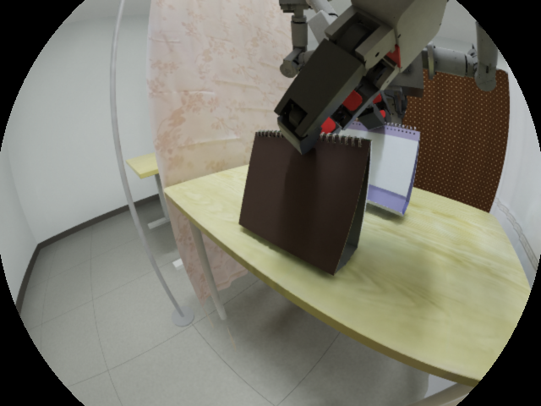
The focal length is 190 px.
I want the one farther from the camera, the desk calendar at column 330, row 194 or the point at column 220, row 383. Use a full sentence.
Of the desk calendar at column 330, row 194 and the point at column 220, row 383, the more distant from the viewpoint is the point at column 220, row 383.
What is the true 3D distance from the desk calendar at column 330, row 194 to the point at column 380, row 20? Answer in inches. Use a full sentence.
Between the desk calendar at column 330, row 194 and the point at column 380, row 20, the distance is 7.6 in.
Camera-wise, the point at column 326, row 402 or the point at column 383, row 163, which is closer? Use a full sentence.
Out of the point at column 326, row 402 and the point at column 383, row 163, closest to the camera is the point at column 383, row 163.
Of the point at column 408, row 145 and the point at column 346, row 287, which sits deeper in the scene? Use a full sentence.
Looking at the point at column 408, row 145 and the point at column 346, row 287, the one further back is the point at column 408, row 145.
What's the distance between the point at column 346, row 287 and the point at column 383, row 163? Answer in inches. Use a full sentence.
The real-world distance between the point at column 346, row 287 and the point at column 383, row 163 is approximately 10.4 in.
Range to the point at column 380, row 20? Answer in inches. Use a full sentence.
Measured from the camera, the point at column 380, row 20 is 3.1 in away.
